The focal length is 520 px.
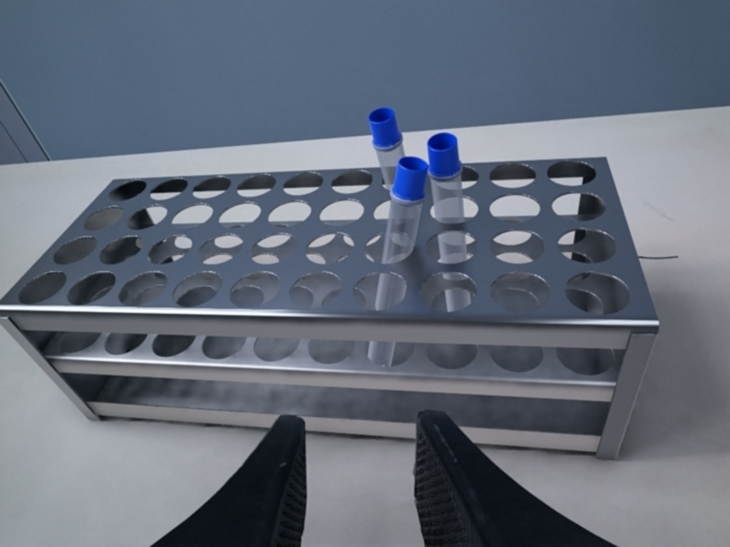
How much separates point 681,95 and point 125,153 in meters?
0.88

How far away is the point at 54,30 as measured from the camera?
2.565 ft

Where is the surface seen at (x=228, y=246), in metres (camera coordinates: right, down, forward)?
(-0.102, -0.021, 0.388)

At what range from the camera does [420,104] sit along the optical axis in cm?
76.6

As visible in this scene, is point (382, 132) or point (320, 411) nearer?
point (382, 132)

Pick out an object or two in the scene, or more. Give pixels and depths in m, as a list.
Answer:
- metal test tube rack (226, 349): 0.304 m

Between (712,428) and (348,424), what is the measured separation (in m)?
0.16

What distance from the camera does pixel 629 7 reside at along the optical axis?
63.7 cm

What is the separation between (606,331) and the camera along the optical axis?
0.17m

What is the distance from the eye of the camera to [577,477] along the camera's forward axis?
22.3cm

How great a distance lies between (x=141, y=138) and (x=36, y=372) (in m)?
0.67

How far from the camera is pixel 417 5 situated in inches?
26.56

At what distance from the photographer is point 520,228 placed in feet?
0.71

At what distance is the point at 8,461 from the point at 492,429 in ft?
0.82

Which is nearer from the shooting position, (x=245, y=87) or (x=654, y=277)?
(x=654, y=277)

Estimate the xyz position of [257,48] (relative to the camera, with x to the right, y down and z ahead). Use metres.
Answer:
(-0.155, -0.326, 0.749)

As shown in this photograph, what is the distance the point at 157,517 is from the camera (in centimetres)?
23.9
